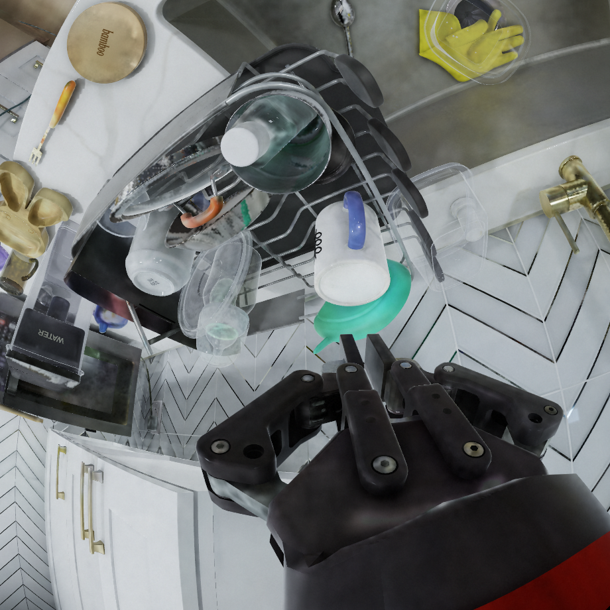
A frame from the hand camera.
the white mug @ (343, 268) camera distance: 29.5 centimetres
Euclidean distance the white mug @ (343, 268) to the glass pot lid @ (172, 175): 18.1 centimetres
shallower of the glass pot lid @ (172, 175) and the cabinet door @ (140, 587): the glass pot lid
camera-to-spot at (217, 546) distance: 23.7 centimetres
distance from camera to the round wooden disc @ (95, 56): 17.6 centimetres
est. distance the spot at (217, 546) to the dish rack @ (93, 244): 36.8 centimetres
the dish rack @ (93, 244) depth from viewpoint: 29.2 centimetres
farther from viewpoint the spot at (427, 328) vs the spot at (88, 290): the spot at (427, 328)
